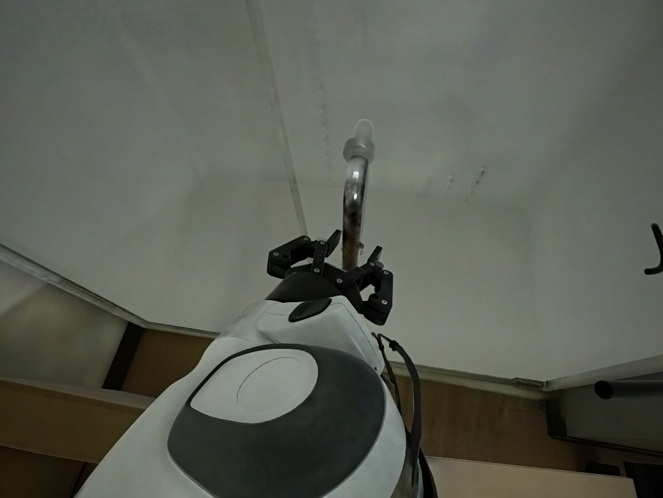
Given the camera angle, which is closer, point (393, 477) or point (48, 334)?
point (393, 477)

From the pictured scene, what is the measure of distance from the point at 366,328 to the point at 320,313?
35 millimetres

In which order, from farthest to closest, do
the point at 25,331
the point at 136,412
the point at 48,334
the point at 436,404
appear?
the point at 436,404 → the point at 48,334 → the point at 25,331 → the point at 136,412

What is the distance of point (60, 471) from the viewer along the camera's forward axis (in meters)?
0.831

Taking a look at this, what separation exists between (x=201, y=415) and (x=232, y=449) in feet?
0.086

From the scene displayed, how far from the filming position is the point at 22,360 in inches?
37.99

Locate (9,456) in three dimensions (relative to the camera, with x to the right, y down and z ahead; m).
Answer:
(-0.643, 0.413, 0.723)

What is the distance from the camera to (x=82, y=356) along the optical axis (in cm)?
117.5

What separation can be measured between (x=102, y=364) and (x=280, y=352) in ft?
4.532

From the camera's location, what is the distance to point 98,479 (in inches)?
7.07

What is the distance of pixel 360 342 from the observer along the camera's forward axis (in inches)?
9.63

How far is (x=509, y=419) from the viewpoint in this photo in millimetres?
1275

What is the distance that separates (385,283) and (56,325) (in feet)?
3.658

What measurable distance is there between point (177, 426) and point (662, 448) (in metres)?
1.371

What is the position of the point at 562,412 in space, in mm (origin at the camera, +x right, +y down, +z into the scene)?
(763, 539, 1193)

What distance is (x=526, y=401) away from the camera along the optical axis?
1.297 meters

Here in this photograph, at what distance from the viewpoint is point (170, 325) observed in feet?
4.758

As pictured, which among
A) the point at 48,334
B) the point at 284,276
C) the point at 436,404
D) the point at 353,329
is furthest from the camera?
the point at 436,404

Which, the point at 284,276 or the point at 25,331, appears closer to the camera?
the point at 284,276

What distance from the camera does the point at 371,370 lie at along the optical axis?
17.9cm

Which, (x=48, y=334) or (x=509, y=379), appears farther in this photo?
(x=509, y=379)

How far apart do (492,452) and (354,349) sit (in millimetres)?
1285

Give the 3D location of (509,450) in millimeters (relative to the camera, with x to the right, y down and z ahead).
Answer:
(608, 687, 1233)
